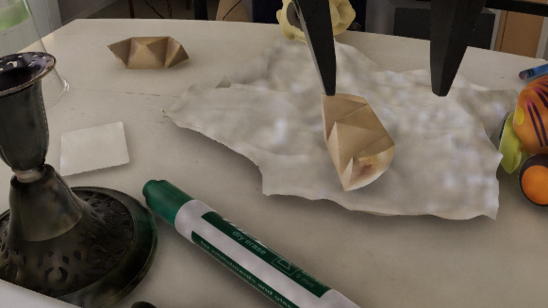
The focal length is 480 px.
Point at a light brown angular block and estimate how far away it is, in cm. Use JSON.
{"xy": [363, 136], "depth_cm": 21.7}
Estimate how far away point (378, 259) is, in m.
0.192
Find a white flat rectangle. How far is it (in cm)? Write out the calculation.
Location: (107, 148)
Endpoints: (61, 155), (126, 142)
Size in pixels = √((126 − 61)² + (155 − 142)²) = 66 px
True size ≈ 4.0 cm
Depth = focal length × true size / size in pixels = 480 × 4.0 / 66 = 29.1 cm
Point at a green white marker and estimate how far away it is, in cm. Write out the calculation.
Location: (219, 240)
Endpoints: (258, 291), (281, 256)
Size in pixels = √((281 − 258)² + (291 − 256)²) = 42 px
True size ≈ 1.6 cm
Depth = focal length × true size / size in pixels = 480 × 1.6 / 42 = 18.3 cm
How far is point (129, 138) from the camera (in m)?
0.289
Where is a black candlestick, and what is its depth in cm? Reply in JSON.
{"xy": [17, 96], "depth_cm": 15.4}
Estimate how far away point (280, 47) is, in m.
0.372
